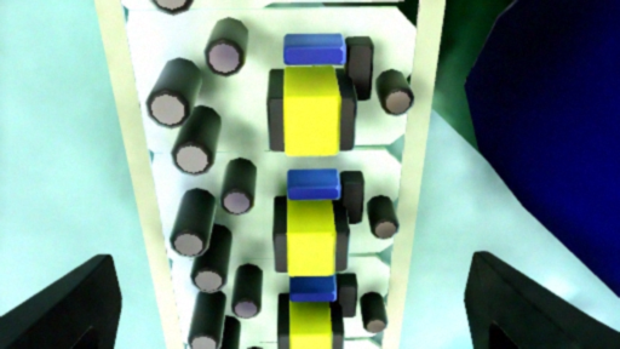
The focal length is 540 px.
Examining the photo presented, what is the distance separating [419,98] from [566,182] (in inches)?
1.59

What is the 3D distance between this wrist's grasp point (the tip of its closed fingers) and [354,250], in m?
0.021

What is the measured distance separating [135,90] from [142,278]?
0.172 feet

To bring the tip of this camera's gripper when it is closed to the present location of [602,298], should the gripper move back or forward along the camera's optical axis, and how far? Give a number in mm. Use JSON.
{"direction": "forward", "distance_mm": 31}

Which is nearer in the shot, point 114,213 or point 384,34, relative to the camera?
point 384,34

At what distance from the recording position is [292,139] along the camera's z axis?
98 millimetres

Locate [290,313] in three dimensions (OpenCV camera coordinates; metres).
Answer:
(-0.005, 0.034, 0.132)

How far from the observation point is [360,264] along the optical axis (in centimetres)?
13.3

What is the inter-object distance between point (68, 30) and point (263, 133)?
0.042 m

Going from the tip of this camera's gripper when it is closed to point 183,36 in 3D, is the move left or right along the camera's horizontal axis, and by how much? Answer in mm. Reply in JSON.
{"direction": "left", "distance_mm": 20}

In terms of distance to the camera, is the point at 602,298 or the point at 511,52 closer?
the point at 511,52

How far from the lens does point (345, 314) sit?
136 millimetres

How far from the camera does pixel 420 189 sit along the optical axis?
0.409 feet

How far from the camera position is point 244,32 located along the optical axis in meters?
0.098

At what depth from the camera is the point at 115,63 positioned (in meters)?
0.103

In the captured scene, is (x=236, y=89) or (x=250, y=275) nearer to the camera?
(x=236, y=89)

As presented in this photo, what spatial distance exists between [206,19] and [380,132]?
42 millimetres

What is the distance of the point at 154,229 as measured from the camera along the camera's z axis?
0.411 ft

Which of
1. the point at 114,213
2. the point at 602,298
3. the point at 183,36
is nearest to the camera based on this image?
the point at 183,36

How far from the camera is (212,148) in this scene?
0.325 ft

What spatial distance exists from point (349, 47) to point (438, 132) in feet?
0.100

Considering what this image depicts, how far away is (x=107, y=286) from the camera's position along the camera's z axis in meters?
0.107

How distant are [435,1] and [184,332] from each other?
10.3 cm

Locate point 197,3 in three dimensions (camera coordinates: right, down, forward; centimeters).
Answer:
(-2.0, -3.1, 9.8)

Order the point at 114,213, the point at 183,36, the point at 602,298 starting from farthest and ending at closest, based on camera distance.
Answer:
1. the point at 602,298
2. the point at 114,213
3. the point at 183,36

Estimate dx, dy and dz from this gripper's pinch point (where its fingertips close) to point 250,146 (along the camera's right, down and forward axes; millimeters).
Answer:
(-9, -27, -1)

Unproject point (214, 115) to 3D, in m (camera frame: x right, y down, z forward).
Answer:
(-0.019, -0.012, 0.108)
